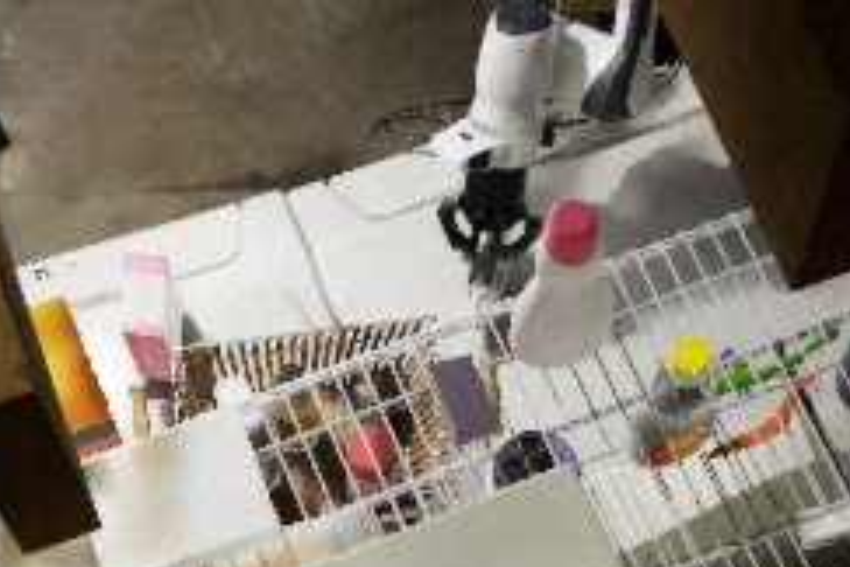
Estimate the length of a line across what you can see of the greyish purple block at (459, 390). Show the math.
True span ~ 7.6 cm
Opposite edges: (447, 360), (479, 438)
Span in pixels = sqrt((479 - 447)**2 + (438 - 360)**2) = 84 px
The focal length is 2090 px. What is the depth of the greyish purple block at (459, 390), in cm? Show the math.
Depth = focal length * true span / span in pixels = 2090 * 7.6 / 84 = 189.1 cm
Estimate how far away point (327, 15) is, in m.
3.891
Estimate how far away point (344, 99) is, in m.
3.833
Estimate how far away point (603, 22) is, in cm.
362.7
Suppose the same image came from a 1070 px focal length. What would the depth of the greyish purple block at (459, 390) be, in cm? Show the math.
Depth = focal length * true span / span in pixels = 1070 * 7.6 / 84 = 96.8 cm
